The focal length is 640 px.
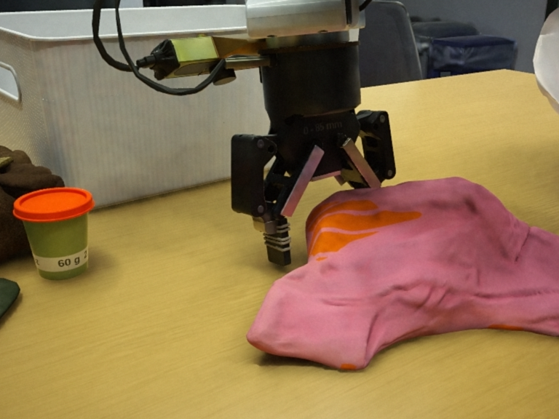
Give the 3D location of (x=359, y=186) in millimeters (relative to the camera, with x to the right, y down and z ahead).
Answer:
(69, -20, 544)

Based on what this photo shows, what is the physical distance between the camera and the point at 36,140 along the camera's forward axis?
24.61 inches

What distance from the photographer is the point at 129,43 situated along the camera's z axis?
0.583m

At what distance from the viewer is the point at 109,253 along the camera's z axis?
1.749ft

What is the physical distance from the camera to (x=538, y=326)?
1.340 feet

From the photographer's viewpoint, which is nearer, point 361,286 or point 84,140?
point 361,286

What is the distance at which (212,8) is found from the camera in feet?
3.055

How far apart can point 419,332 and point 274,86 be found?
203 mm

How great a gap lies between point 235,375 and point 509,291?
0.619 ft

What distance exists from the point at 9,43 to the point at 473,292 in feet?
1.555

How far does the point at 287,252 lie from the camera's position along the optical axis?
49.0cm

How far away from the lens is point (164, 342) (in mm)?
408

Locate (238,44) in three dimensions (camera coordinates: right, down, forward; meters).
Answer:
(-0.032, -0.128, 0.500)

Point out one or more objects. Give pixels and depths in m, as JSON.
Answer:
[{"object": "small green tub", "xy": [67, 239], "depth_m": 0.476}, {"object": "pink cloth", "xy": [390, 235], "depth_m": 0.443}]

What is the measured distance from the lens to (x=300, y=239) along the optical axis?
555 mm

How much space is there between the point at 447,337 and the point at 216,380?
14.9 cm

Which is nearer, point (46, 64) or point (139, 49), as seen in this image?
point (46, 64)

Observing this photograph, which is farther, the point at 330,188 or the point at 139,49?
the point at 330,188
